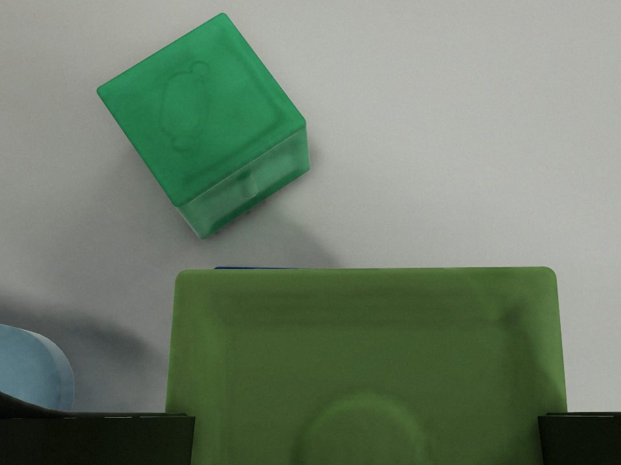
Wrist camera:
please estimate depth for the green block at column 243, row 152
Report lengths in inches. 9.8
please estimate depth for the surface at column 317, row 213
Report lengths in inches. 11.7
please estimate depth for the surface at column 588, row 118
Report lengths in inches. 12.0
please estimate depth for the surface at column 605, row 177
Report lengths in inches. 11.8
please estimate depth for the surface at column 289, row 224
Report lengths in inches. 11.7
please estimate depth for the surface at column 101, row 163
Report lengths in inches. 12.0
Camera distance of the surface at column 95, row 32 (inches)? 12.6
